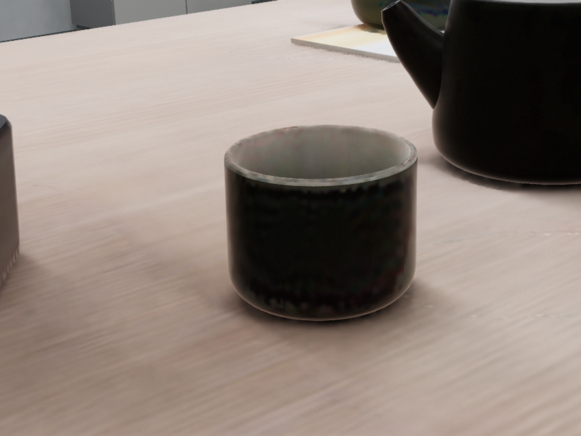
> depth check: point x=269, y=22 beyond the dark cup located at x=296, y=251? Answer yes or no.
Yes.
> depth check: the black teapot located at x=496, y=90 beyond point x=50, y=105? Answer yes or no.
No.
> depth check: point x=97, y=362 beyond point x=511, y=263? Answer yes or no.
No.
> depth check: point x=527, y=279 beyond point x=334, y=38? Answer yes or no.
No.
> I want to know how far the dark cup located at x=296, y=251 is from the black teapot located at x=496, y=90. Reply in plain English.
My estimate is 0.145m.
